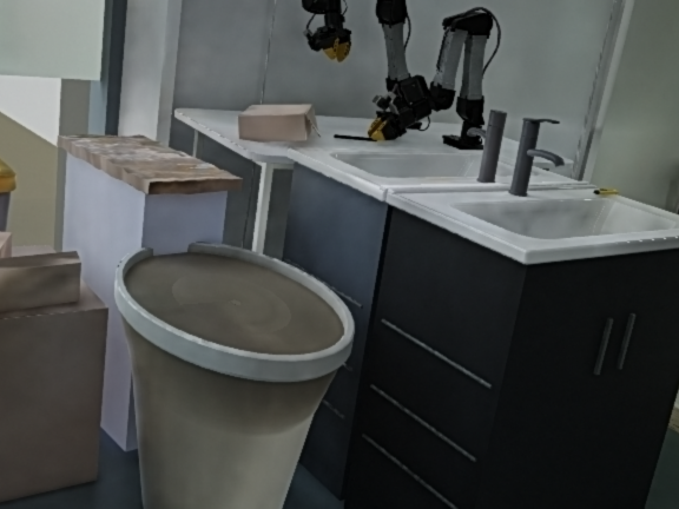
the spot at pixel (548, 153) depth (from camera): 1.8 m
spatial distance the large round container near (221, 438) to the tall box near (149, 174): 0.7 m
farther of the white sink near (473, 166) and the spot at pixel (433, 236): the white sink near (473, 166)
